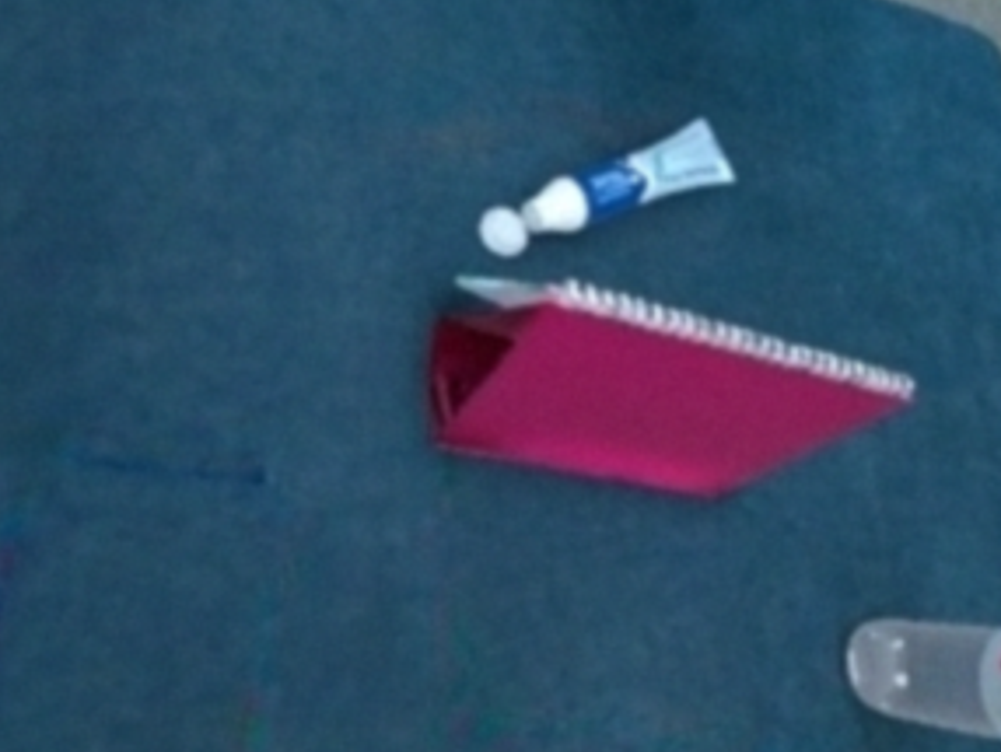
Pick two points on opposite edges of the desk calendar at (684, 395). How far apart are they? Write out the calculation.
Physical span ≈ 24.4 cm
Edges: (431, 350), (856, 426)
Span in pixels = √((856 − 431)² + (426 − 350)²) = 432 px
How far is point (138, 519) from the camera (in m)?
0.364
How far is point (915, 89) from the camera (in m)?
0.736
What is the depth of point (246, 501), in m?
0.387
